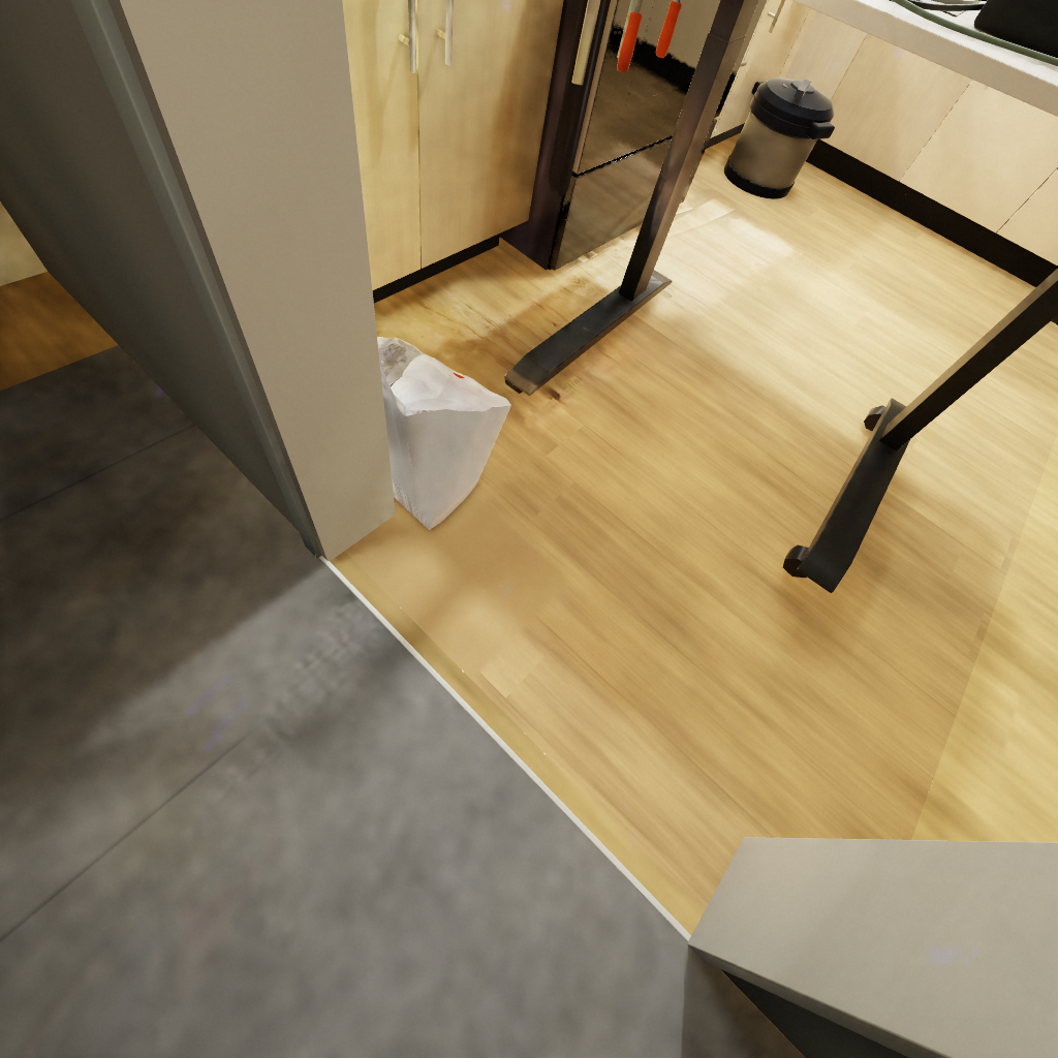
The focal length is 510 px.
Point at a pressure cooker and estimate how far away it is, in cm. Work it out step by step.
Position in the image: (785, 101)
Endpoints: (743, 124), (811, 148)
Apparent size = √((811 − 743)² + (148 − 124)²) = 72 px
Actual size ≈ 26.9 cm
Depth = focal length × actual size / apparent size = 510 × 26.9 / 72 = 190.5 cm
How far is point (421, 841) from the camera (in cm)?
76.5
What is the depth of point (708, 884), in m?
0.802
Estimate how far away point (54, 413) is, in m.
1.024
